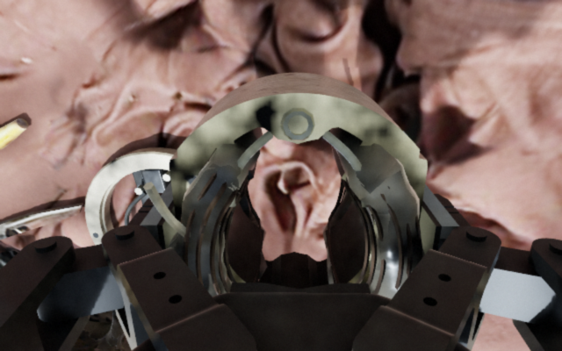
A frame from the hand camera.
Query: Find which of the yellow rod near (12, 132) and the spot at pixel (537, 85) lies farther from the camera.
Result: Farther: the yellow rod near (12, 132)
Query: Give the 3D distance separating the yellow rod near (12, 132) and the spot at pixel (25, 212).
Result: They're about 0.070 m apart.
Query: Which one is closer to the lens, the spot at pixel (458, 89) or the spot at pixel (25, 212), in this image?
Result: the spot at pixel (458, 89)
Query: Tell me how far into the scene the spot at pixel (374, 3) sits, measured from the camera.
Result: Somewhere near 0.188 m.
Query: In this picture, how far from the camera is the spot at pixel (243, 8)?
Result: 0.192 m.
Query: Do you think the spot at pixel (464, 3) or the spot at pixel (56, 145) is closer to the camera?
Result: The spot at pixel (464, 3).
